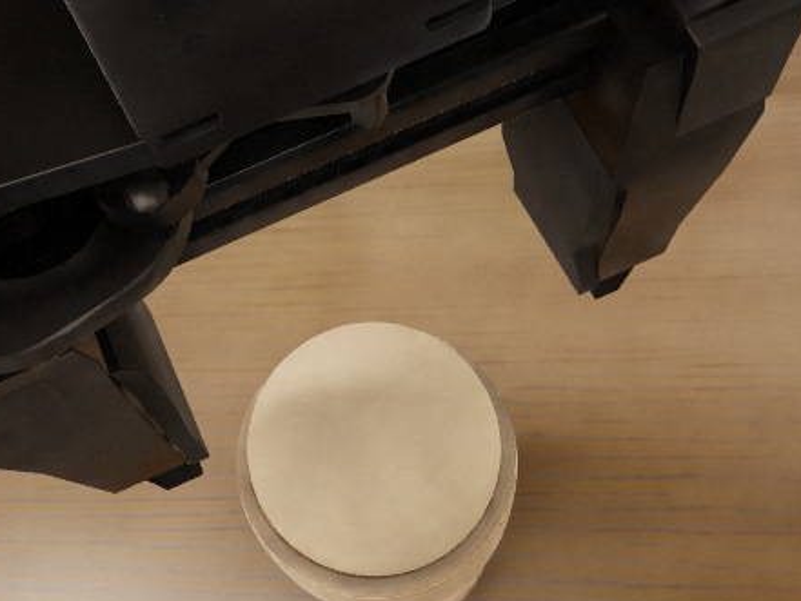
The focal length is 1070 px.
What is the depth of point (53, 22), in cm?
8.2
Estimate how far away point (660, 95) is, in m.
0.097
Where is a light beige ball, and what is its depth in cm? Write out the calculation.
Position in the image: (418, 431)
Edges: (247, 449), (500, 449)
Span in the image = 500 − 247 = 253 px
Physical span ≈ 3.9 cm
Distance from the camera = focal length × physical span / span in the image = 1070 × 3.9 / 253 = 16.5 cm
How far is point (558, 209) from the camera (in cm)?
12.5
